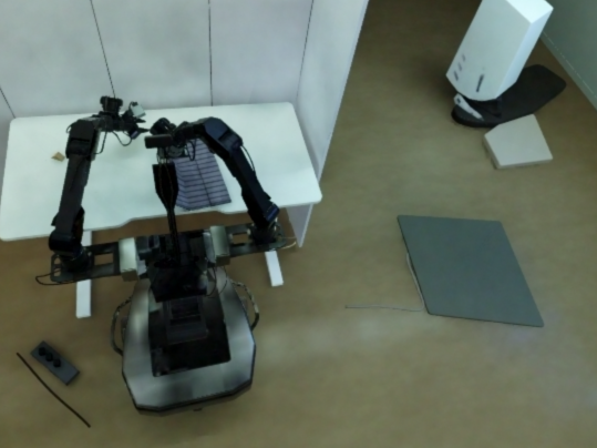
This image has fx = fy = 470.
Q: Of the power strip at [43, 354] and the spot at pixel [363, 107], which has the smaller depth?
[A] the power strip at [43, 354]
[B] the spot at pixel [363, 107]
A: [A]
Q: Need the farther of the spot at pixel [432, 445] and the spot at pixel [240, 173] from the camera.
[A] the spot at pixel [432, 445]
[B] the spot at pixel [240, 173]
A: [A]
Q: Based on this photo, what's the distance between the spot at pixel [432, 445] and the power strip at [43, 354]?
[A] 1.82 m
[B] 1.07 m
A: [A]
